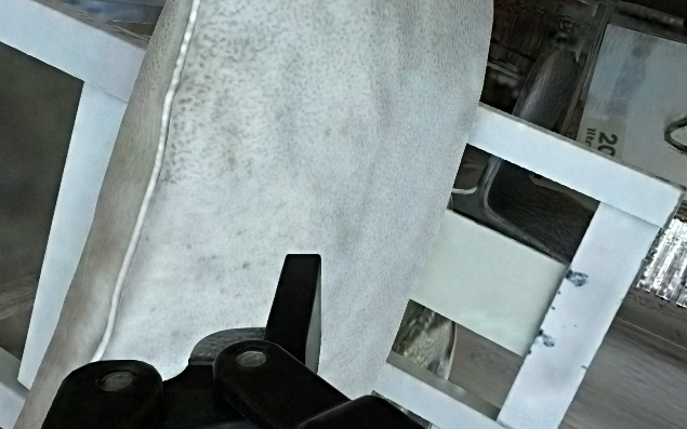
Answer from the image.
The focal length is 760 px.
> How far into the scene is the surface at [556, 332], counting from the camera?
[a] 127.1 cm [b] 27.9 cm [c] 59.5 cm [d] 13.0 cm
[c] 59.5 cm
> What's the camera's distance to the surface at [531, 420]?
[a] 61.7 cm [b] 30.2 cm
[a] 61.7 cm
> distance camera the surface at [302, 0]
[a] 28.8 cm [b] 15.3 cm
[a] 28.8 cm
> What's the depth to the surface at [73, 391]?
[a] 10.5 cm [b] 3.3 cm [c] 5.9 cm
[a] 10.5 cm
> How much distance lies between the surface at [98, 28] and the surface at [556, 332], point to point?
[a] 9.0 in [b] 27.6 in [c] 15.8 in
[c] 15.8 in
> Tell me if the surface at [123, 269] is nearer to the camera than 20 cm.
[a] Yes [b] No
[b] No
